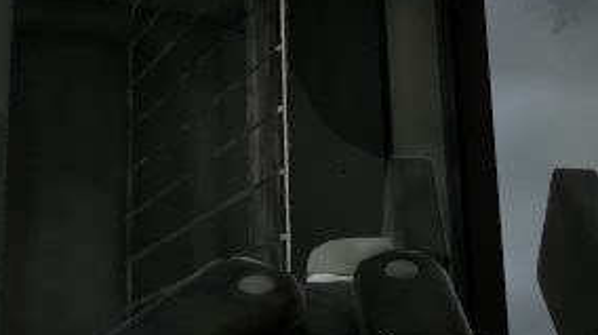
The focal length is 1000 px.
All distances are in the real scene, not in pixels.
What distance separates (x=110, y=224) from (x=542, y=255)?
0.414 m

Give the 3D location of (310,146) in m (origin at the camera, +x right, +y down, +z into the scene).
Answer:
(0.006, -0.010, 0.474)

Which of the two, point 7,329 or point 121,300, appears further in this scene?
point 121,300

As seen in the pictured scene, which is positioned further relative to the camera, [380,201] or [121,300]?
[121,300]

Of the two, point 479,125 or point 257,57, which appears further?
point 257,57

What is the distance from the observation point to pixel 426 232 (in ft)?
0.457

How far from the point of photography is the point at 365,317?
0.115 metres

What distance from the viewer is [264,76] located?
476 mm

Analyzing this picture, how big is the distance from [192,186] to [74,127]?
0.074 meters

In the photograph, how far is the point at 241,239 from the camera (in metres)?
0.538

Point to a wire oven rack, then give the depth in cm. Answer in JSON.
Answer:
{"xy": [283, 55], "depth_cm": 37.4}

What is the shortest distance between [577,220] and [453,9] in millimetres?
261

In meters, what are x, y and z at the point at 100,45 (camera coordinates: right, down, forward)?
(-0.116, -0.071, 0.582)

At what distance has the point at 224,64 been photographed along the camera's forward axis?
0.584 meters

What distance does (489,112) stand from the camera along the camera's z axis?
0.361 m

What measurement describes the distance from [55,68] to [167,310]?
47.6cm

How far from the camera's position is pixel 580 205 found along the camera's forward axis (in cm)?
15.1

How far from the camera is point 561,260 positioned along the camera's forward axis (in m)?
0.157
